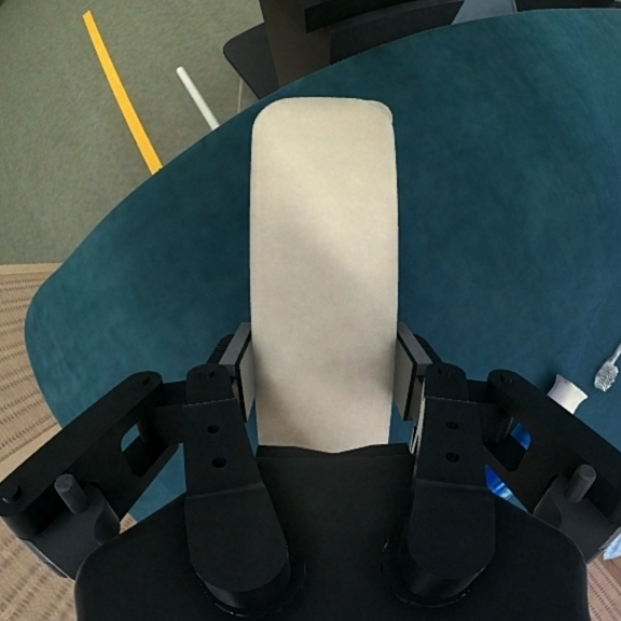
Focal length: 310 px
end-effector offset to the white toothbrush at (x=602, y=376) (cm): 24.9 right; 6.1 down; 4.4 forward
